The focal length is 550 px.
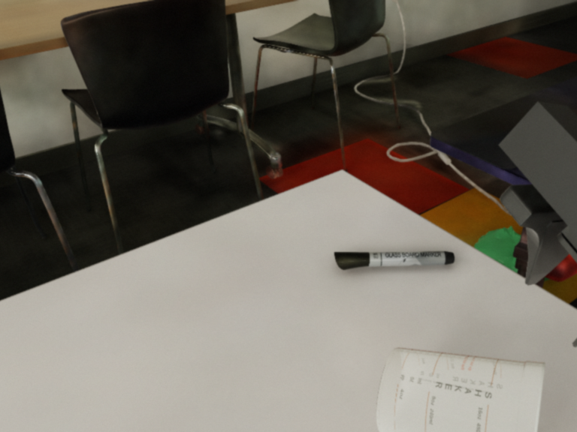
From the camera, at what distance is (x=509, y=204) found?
0.960 feet

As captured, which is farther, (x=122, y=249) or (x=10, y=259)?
(x=10, y=259)

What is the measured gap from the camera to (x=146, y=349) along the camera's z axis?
548 millimetres

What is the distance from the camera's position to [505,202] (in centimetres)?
29.4

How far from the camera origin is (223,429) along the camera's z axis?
0.47m

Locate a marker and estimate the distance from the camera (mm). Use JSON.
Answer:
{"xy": [394, 258], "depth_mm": 621}

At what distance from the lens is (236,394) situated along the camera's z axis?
49.6 cm

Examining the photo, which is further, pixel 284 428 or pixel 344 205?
pixel 344 205

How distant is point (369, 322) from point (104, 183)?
1.29 meters

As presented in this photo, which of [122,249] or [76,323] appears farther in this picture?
[122,249]

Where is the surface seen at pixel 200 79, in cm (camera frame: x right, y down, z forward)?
(-26.6, -41.1, 168.4)

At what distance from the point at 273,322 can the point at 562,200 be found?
388 millimetres

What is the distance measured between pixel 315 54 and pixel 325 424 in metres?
1.92

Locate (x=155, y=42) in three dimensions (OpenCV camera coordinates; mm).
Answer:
(-366, -478, 1538)

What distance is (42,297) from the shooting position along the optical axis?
2.043 feet

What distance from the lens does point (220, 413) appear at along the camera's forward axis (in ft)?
1.57

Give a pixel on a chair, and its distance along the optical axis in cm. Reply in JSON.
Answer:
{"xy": [335, 40], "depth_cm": 210.5}

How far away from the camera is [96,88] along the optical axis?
1.55 metres

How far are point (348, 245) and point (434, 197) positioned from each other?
5.031ft
